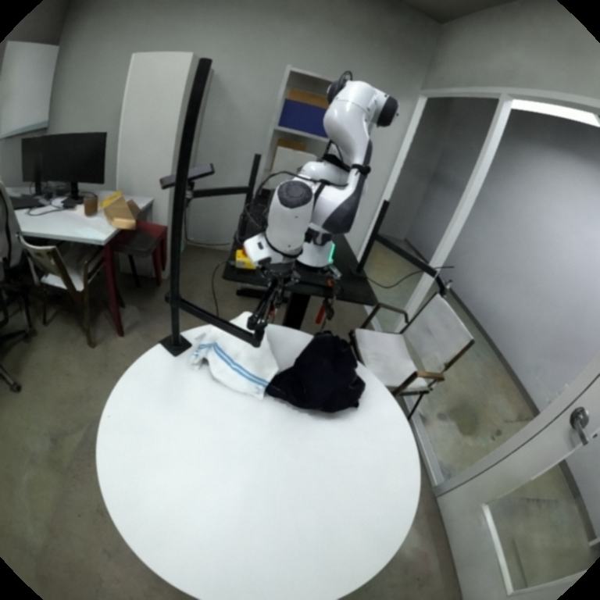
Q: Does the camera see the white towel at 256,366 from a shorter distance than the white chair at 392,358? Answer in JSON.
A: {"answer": true}
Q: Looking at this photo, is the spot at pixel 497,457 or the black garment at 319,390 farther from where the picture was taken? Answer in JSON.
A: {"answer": "spot at pixel 497,457"}
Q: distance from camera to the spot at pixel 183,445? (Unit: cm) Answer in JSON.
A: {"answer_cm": 54.6}
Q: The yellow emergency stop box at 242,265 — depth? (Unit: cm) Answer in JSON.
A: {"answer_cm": 93.5}
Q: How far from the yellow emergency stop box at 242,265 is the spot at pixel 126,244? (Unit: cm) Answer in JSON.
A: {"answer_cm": 91.5}
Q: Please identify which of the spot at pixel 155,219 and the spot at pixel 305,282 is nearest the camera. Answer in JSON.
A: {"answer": "spot at pixel 305,282"}
